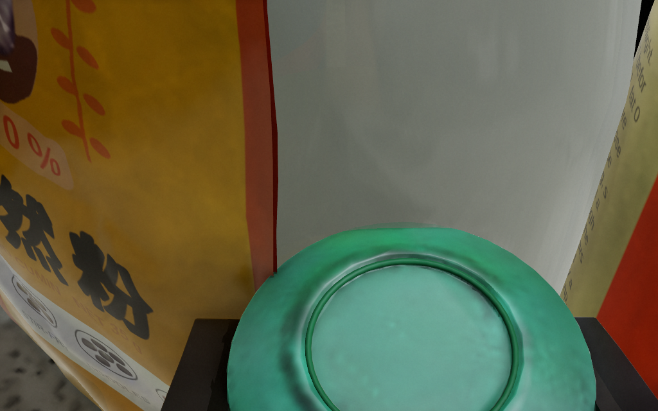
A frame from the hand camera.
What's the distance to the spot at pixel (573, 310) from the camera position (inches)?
5.3 inches
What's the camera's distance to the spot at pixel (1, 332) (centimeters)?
22.1 centimeters
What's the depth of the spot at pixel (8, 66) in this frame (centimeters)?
10.5 centimeters
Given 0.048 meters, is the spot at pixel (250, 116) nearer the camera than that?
nope
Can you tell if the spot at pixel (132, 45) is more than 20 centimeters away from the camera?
nope
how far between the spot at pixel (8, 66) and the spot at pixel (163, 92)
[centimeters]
3.6 centimeters
